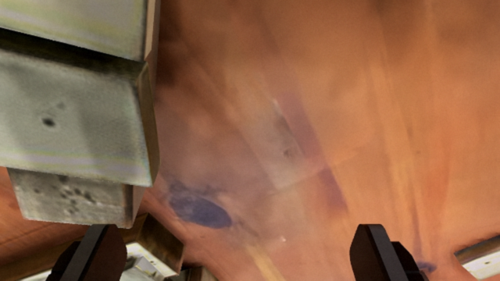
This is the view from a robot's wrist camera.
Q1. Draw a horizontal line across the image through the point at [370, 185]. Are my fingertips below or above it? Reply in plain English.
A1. The fingertips appear below the point at [370, 185] in the image.

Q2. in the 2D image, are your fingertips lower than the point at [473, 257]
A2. No.

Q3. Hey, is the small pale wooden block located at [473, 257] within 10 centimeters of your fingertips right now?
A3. no

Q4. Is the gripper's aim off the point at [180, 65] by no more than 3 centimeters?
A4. no

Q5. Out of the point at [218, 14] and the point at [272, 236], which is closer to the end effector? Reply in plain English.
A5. It's the point at [218, 14].

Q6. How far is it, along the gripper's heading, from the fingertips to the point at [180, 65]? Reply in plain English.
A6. Around 6.4 centimeters forward.

